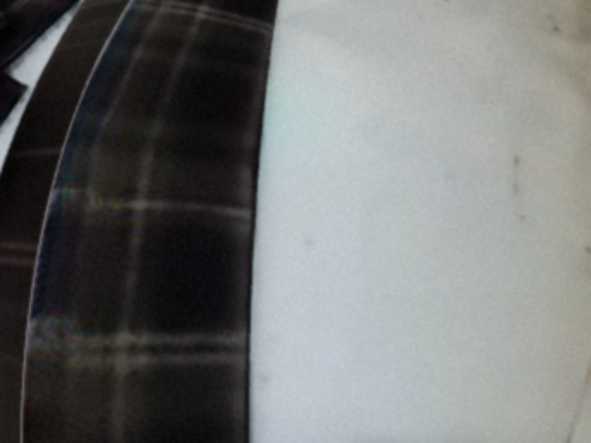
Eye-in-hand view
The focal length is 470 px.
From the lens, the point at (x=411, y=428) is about 0.121 m away.
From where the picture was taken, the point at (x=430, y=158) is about 0.168 m away.
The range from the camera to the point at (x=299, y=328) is 0.141 m.
